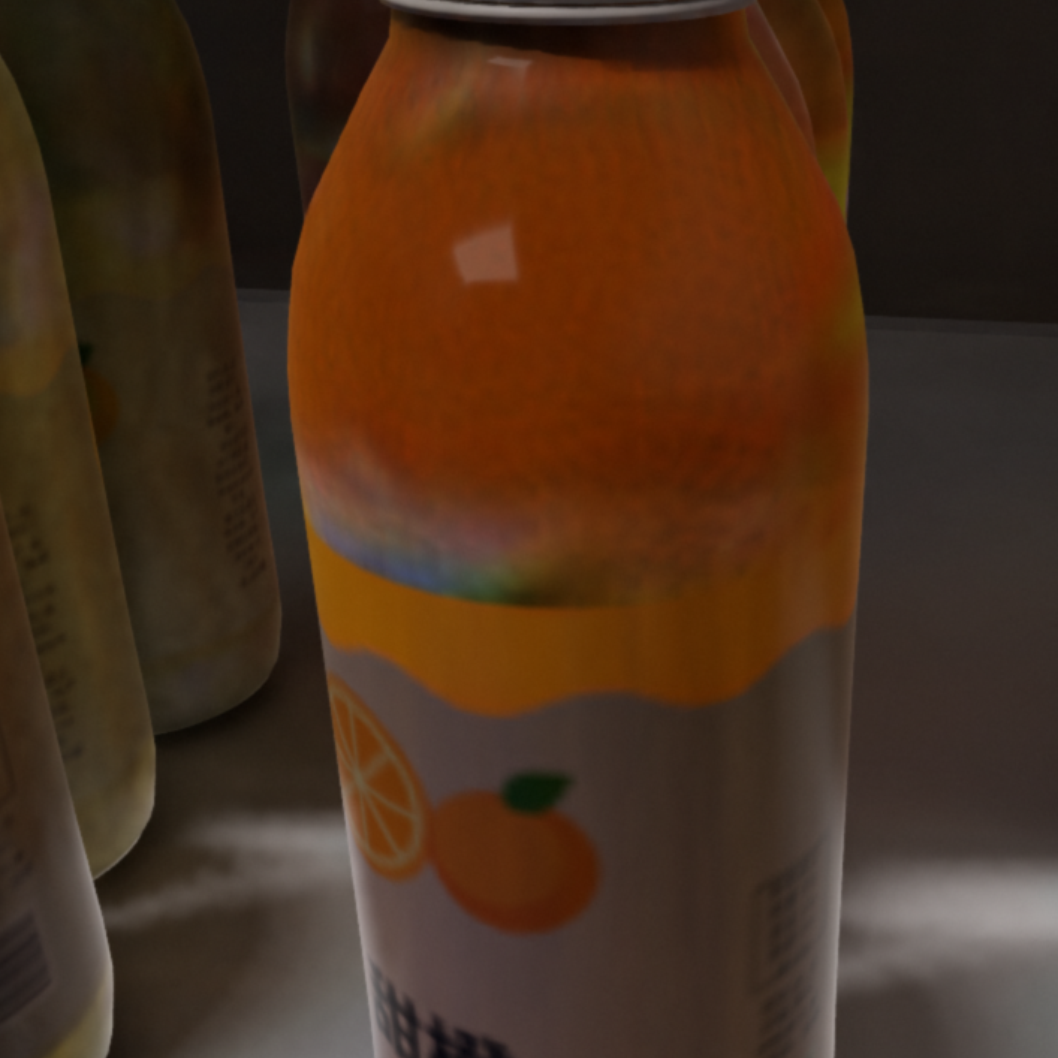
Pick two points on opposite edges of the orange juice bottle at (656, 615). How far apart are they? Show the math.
Real size ≈ 6.2 cm
Endpoints: (318, 615), (855, 615)
Apparent size = 855 - 318 = 537 px
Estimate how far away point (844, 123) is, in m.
0.310
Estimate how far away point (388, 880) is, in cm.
19.2
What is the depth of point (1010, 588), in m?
0.450
